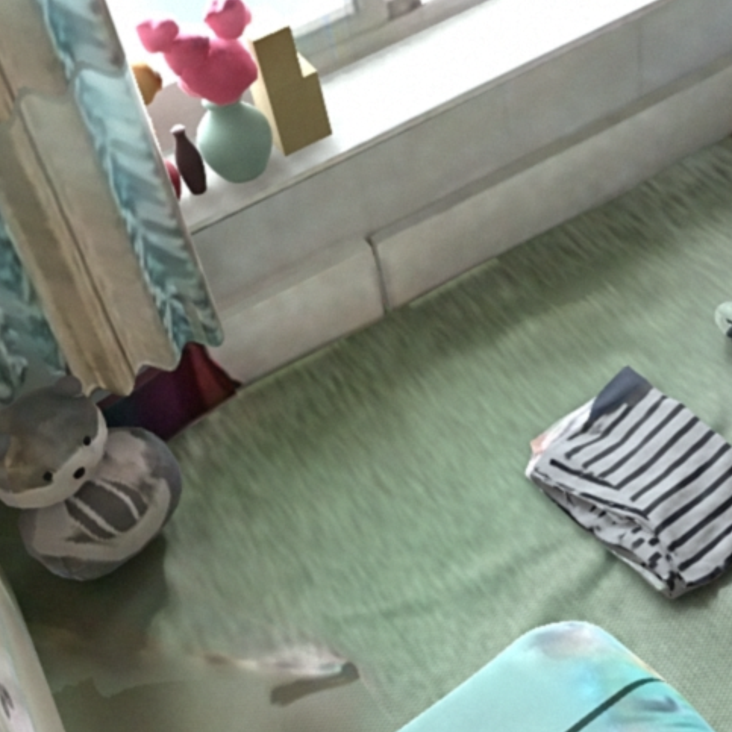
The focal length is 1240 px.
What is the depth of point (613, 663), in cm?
137.7
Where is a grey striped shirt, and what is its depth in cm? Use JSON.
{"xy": [613, 479], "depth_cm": 192.3}
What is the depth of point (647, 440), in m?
1.968
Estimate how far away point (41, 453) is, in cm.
179.7
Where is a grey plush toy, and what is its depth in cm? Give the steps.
Location: (126, 494)
Edges: (26, 392), (134, 555)
Span in the image = √((134 - 26)² + (555 - 392)²) = 196 px
Real span ≈ 30.8 cm
Depth = focal length · real span / span in the image = 1240 · 30.8 / 196 = 194.9 cm
